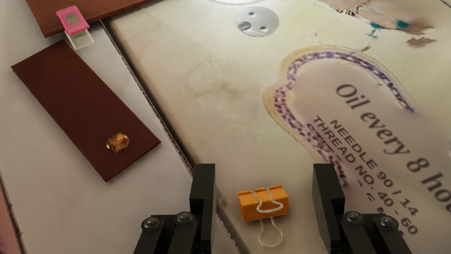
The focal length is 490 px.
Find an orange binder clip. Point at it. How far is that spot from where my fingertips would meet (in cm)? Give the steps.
Where the fingertips would meet: pixel (264, 183), depth: about 18.2 cm
Orange binder clip: pixel (252, 205), depth: about 19.4 cm
Ahead = object depth - fingertip depth = 19.4 - 18.2 = 1.2 cm
Right of the fingertips: about -0.4 cm
Down from the fingertips: about 1.1 cm
Straight-line distance = sqrt(ahead^2 + right^2 + down^2) = sqrt(1.2^2 + (-0.4)^2 + 1.1^2) = 1.7 cm
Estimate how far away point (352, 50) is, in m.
0.26
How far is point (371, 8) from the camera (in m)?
0.28
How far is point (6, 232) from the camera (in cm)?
19.9
